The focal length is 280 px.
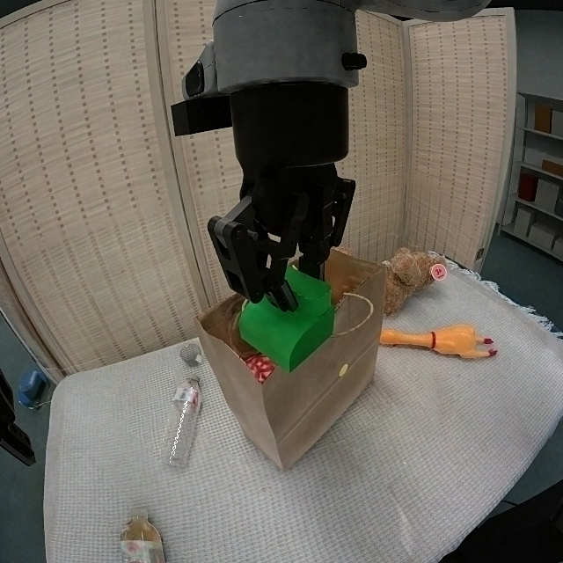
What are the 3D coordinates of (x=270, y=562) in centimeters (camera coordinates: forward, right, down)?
(26.5, -1.7, 42.6)

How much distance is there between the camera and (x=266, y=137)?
0.443 feet

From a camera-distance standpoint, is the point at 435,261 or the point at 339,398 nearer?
the point at 339,398

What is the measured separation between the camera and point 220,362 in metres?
0.344

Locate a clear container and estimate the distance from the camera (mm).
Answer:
[192, 358], 658 mm

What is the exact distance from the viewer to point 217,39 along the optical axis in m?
0.110

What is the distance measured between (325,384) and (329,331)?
180 mm

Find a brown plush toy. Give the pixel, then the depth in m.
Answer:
(414, 268), 0.643 m

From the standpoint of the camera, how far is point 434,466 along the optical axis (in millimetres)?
364

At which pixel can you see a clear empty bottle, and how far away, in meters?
(174,452), 0.397 meters

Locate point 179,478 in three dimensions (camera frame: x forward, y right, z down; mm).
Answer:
(395, -186, 362)

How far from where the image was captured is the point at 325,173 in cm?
18.7

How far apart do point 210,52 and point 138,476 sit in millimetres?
622

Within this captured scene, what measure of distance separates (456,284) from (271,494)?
82.2 centimetres

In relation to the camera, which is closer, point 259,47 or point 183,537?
point 259,47

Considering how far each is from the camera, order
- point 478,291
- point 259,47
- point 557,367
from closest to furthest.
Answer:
1. point 259,47
2. point 557,367
3. point 478,291

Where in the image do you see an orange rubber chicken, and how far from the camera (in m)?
(464, 339), 0.530 m

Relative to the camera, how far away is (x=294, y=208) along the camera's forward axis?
0.166 m

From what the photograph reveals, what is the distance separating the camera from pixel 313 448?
0.441 metres

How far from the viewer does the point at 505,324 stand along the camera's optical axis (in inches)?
24.25

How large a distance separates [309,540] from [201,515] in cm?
18.2
